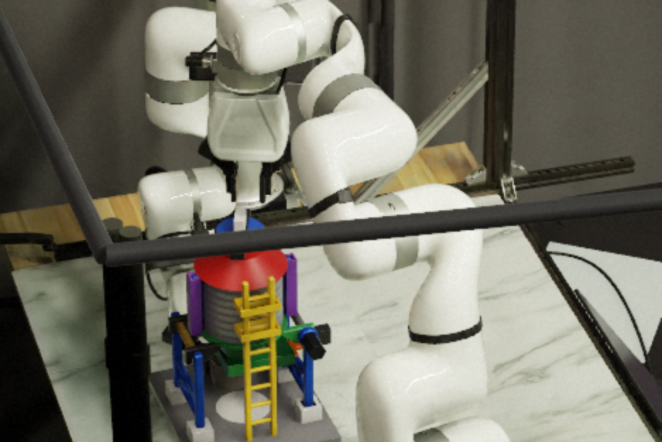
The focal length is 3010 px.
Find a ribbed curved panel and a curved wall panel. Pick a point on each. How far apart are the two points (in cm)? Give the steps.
Ribbed curved panel: pixel (195, 315), depth ≈ 404.8 cm
Curved wall panel: pixel (225, 307), depth ≈ 401.9 cm
Gap in the image plane ≈ 4.1 cm
Depth gap = 404.8 − 401.9 = 2.9 cm
Total distance = √(gap in the image plane² + depth gap²) = √(4.1² + 2.9²) = 5.0 cm
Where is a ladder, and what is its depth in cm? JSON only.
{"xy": [271, 356], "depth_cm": 404.0}
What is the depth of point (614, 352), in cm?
427.5
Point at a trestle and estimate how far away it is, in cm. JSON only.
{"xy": [308, 369], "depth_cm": 410.2}
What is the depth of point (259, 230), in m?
2.87
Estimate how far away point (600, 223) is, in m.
4.93
